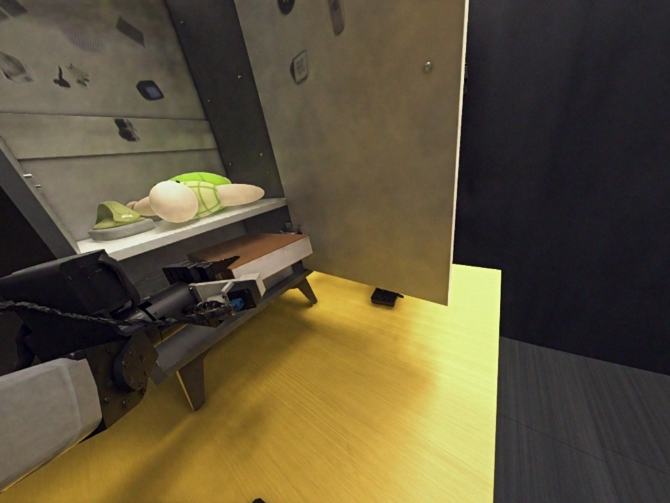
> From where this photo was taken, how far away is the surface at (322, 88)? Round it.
Relative to the camera, the surface at (322, 88) sits at a depth of 33 centimetres.
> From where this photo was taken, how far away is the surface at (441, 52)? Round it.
Relative to the camera, the surface at (441, 52) sits at a depth of 23 centimetres.
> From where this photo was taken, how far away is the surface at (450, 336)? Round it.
Relative to the camera, the surface at (450, 336) sits at a depth of 45 centimetres.
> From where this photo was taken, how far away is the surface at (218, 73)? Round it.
Relative to the camera, the surface at (218, 73) sits at a depth of 50 centimetres.
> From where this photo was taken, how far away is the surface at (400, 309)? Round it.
Relative to the camera, the surface at (400, 309) sits at a depth of 56 centimetres.
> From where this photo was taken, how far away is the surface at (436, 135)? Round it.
Relative to the camera, the surface at (436, 135) sits at a depth of 26 centimetres.
